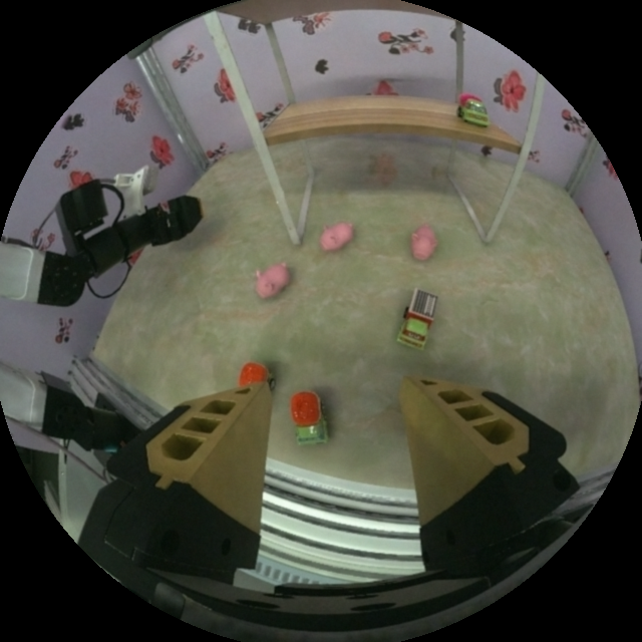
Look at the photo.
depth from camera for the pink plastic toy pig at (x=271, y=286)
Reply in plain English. Roughly 25.5 cm from the viewpoint.
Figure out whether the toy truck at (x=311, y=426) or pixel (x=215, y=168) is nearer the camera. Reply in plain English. The toy truck at (x=311, y=426) is in front.
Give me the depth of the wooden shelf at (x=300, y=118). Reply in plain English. Somewhere near 18.6 cm.
